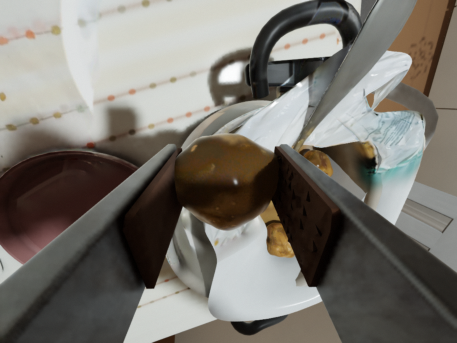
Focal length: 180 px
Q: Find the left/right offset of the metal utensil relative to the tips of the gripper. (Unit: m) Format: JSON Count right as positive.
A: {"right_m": 0.071}
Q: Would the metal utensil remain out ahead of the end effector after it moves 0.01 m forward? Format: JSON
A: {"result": true}
